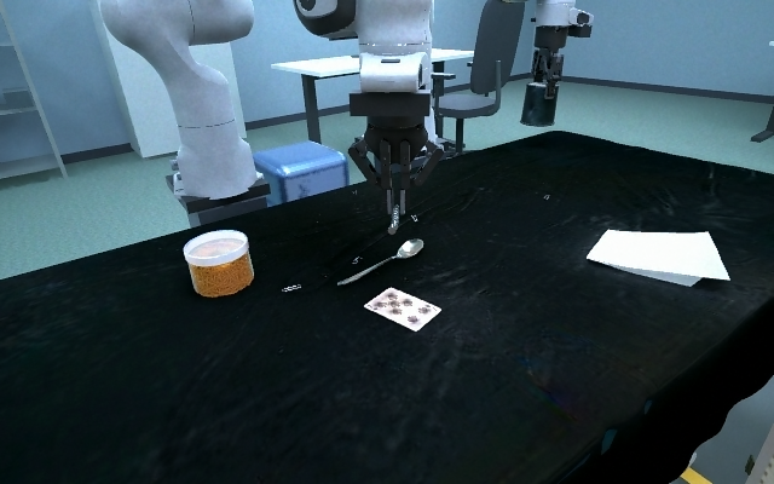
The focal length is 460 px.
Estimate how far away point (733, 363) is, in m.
0.567
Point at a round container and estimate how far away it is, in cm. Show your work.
Pixel: (203, 280)
Endpoints: (192, 281), (252, 269)
Span in pixels = sqrt((252 - 192)^2 + (281 - 269)^2) = 61 px
Physical span: about 8.1 cm
Distance from the camera = focal length * physical span / span in pixels = 460 * 8.1 / 61 = 61.1 cm
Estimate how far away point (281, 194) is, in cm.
112.7
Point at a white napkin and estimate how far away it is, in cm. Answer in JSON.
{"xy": [686, 252], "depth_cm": 64.6}
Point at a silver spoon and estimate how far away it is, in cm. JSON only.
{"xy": [411, 247], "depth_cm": 72.2}
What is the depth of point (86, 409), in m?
0.456
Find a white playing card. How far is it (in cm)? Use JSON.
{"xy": [404, 304], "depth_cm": 59.3}
